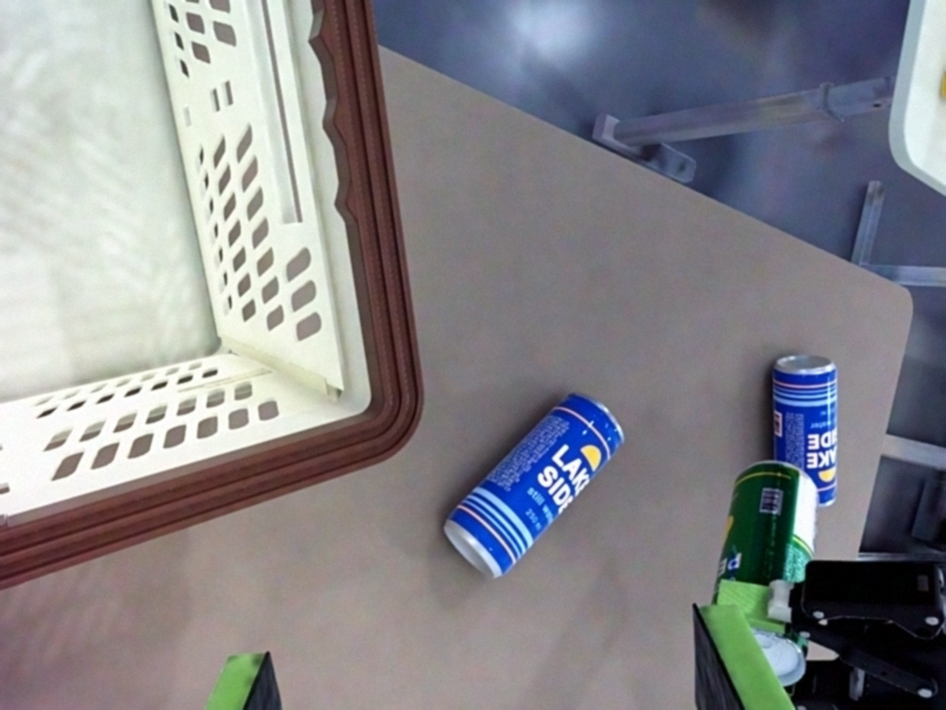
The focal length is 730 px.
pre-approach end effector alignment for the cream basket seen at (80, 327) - Left 190 mm, then up 13 mm
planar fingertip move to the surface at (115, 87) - Left 170 mm, then up 125 mm
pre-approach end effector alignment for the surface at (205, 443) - Left 86 mm, then up 6 mm
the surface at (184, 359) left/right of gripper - Left
